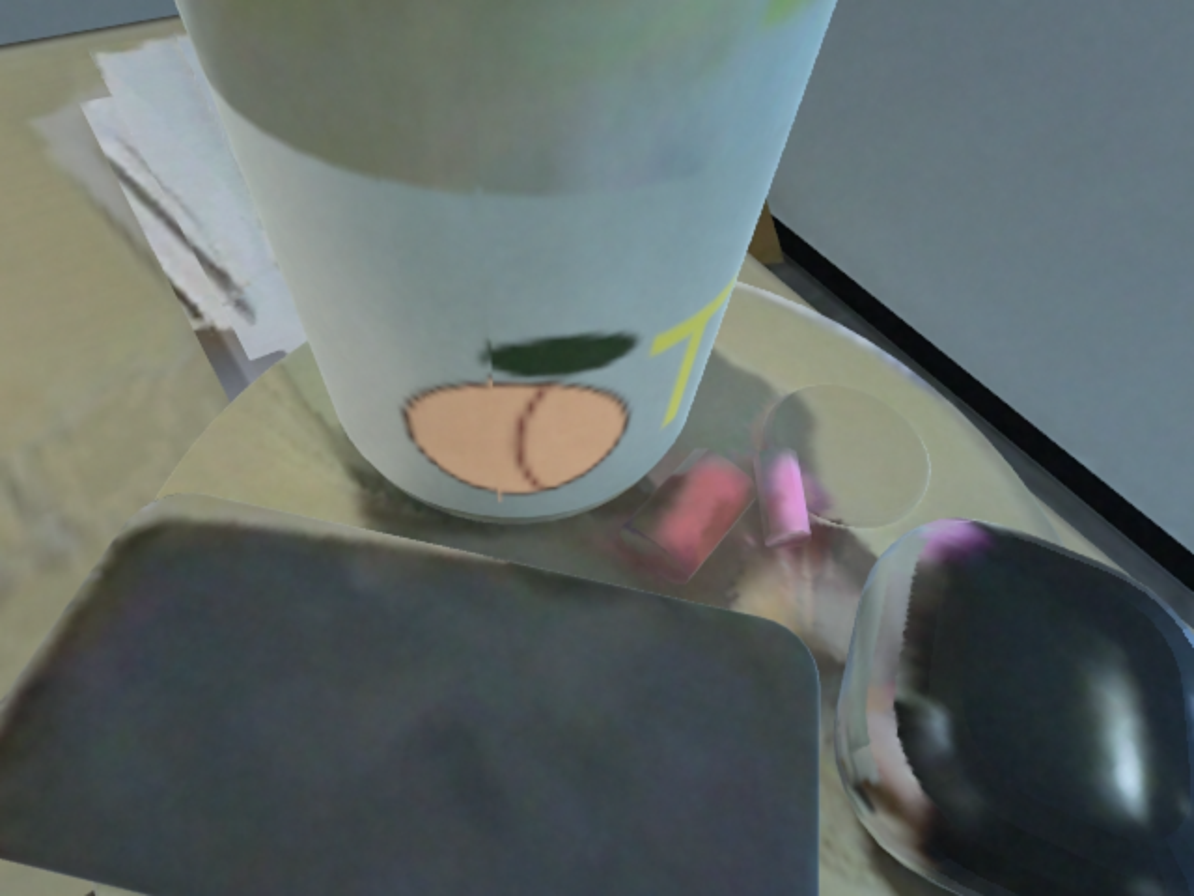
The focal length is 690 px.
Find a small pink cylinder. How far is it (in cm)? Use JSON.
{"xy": [773, 504], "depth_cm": 13.5}
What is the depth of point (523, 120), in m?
0.07
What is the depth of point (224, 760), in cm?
8.6
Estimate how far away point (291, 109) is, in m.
0.07
